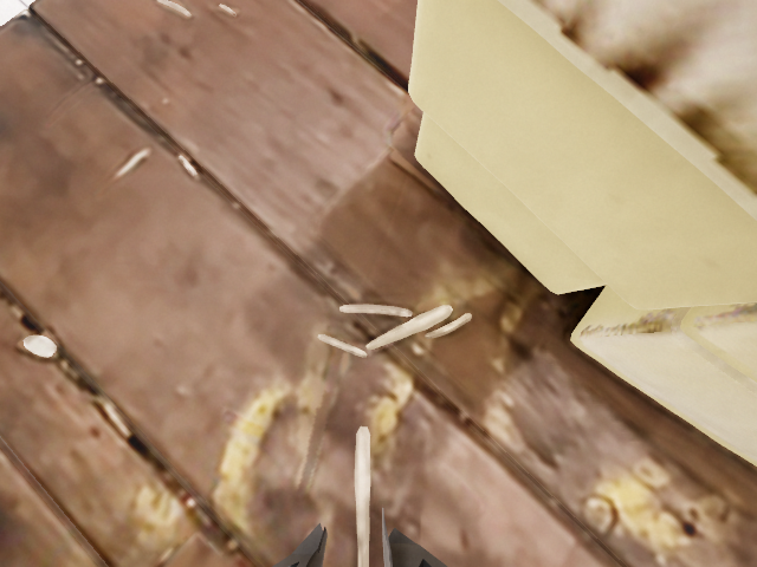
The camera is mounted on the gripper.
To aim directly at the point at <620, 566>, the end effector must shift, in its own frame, down.
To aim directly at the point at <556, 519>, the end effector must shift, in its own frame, down.
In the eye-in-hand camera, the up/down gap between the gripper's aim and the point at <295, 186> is 11.9 cm up.
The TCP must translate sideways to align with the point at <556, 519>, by 7.6 cm to the right.
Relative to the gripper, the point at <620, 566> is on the right.
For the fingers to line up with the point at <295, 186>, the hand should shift 3.0 cm to the left.
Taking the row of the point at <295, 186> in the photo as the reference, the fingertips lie below it.
